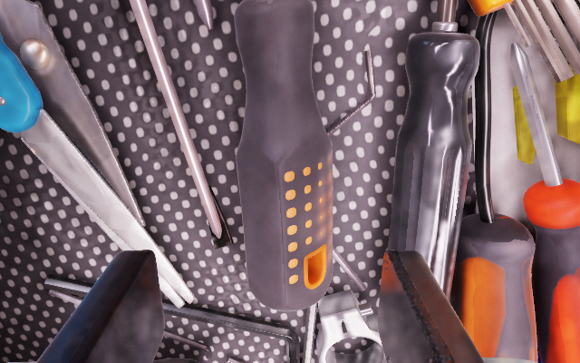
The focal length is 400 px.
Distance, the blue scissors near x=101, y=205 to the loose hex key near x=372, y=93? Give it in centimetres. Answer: about 10.2 cm
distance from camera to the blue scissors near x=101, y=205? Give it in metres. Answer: about 0.139 m
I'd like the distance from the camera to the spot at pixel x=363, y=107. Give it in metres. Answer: about 0.136 m
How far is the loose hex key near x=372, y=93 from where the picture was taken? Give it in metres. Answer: about 0.134 m
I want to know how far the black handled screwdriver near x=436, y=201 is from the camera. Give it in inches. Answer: about 5.0 in
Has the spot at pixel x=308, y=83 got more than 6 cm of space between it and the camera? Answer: yes
